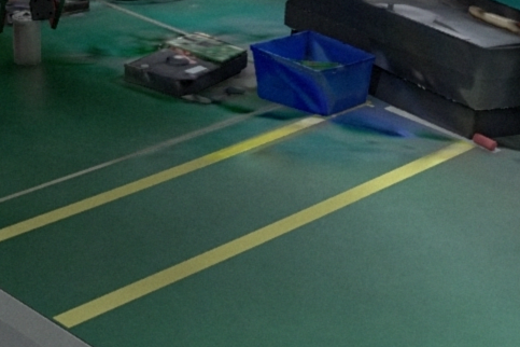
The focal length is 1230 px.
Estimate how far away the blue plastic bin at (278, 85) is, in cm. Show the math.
Physical size ~ 15.1 cm
Edge pixels: (252, 54), (368, 88)
Size in the image = sqrt((368 - 252)**2 + (88 - 54)**2) = 121 px
Distance = focal length * physical size / size in the image = 1230 * 15.1 / 121 = 153.5 cm
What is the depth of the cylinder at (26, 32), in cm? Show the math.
Physical size ~ 6.9 cm
Edge pixels: (26, 10), (26, 65)
Size in the image = 65 - 10 = 55 px
Distance = focal length * physical size / size in the image = 1230 * 6.9 / 55 = 154.3 cm
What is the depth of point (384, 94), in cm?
155.2
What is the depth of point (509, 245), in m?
1.240
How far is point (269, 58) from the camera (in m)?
1.497
